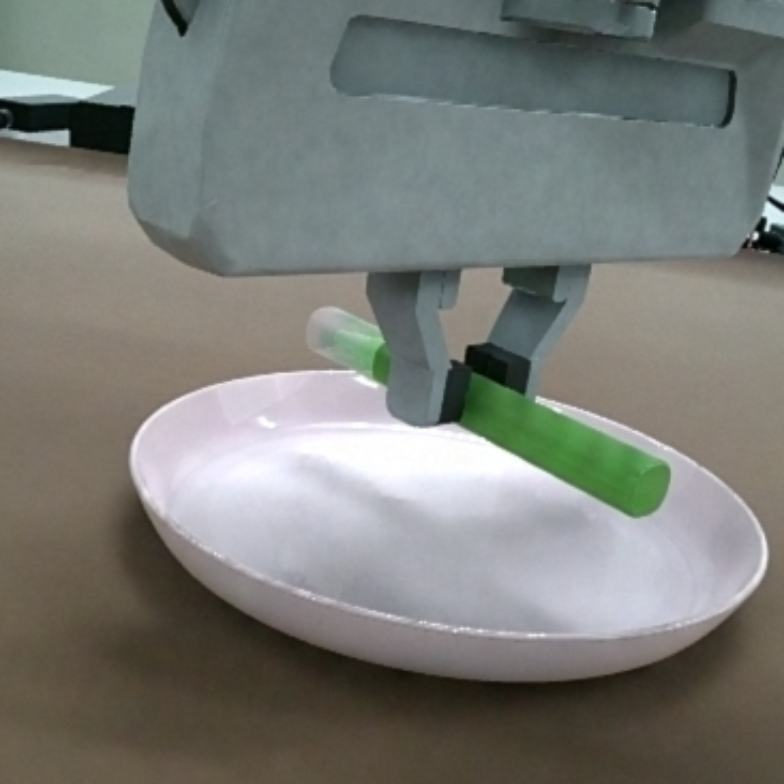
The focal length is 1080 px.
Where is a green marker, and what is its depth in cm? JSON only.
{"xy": [545, 429], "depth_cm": 27.9}
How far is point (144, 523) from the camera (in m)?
0.314
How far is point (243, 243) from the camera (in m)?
0.225
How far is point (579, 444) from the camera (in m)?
0.271
